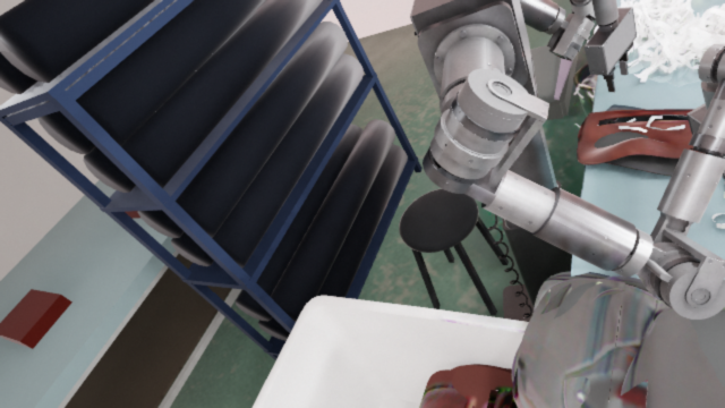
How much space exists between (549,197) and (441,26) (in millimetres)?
341

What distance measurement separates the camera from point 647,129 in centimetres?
119.7

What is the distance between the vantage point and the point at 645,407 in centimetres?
76.3

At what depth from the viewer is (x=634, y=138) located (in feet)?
3.80

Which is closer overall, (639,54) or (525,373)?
(525,373)

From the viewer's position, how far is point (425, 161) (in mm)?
703

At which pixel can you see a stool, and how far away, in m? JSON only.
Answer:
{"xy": [440, 220], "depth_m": 1.762}

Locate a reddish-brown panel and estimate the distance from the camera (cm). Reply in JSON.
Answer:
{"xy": [677, 142], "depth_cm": 113.4}

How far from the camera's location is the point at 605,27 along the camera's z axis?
108.9 centimetres

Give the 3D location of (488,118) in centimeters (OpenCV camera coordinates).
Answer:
(16.1, -10.9, 58.8)

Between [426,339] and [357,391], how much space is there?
0.39 meters

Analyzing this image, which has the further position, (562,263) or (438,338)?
(562,263)

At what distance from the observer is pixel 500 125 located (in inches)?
23.31

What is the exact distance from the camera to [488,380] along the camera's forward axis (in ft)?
3.75

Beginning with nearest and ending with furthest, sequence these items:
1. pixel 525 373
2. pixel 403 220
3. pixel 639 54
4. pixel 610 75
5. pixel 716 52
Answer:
pixel 716 52 → pixel 525 373 → pixel 610 75 → pixel 639 54 → pixel 403 220

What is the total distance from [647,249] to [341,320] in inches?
35.95

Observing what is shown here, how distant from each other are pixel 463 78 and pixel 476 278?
123.9 centimetres

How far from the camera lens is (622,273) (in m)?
0.69

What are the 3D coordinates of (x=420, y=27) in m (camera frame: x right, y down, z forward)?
(0.105, -0.318, 0.830)
